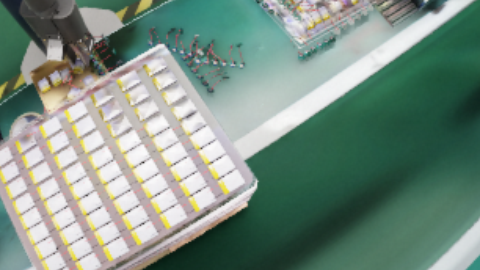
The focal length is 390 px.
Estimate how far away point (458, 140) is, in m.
0.722
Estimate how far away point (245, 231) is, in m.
0.708
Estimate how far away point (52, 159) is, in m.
0.494
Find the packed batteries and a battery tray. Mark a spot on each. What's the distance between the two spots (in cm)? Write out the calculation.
Packed batteries: at (210, 149), depth ~ 48.1 cm
Battery tray: at (218, 135), depth ~ 48.9 cm
Offset across the image ~ 2.0 cm
Depth offset = 48.9 - 48.1 = 0.8 cm
Straight-line distance = sqrt(offset across the image**2 + depth offset**2) = sqrt(2.0**2 + 0.8**2) = 2.2 cm
